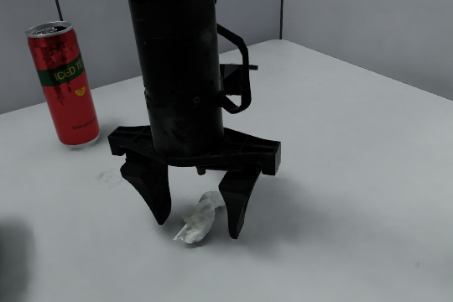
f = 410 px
Please tell me the depth of the red drink can seen at (59, 77) as seen from the camera. Answer in a sentence.
Measured from the camera, the red drink can seen at (59, 77) is 19.1 inches away.
For a two-finger grasp, how wide is the red drink can seen at (59, 77)? Answer in a sentence.
A gripper closing on the red drink can seen at (59, 77) needs an opening of about 2.2 inches.
What would a ruler say the red drink can seen at (59, 77) is, lengthwise? Answer in a sentence.
The length of the red drink can seen at (59, 77) is about 6.1 inches.
